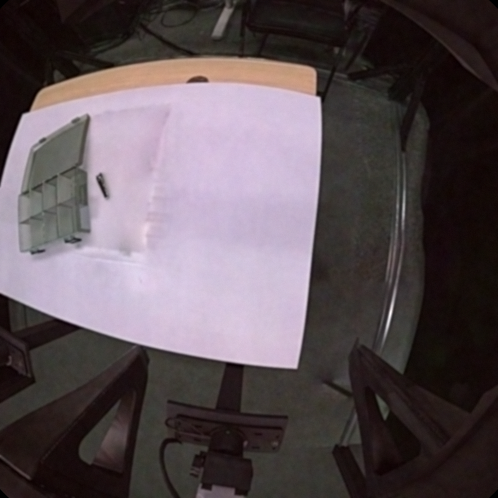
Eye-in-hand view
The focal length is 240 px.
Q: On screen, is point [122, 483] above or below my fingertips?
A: Below.
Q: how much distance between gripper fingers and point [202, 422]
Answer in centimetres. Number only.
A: 37.0
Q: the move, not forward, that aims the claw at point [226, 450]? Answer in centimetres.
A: 3.6 to the left / 32.7 down
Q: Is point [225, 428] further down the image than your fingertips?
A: Yes.
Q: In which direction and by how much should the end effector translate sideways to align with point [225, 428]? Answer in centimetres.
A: 4.2 to the left
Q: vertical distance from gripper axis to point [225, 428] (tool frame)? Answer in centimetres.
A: 34.2 down
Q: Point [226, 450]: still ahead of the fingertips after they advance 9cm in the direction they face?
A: No.
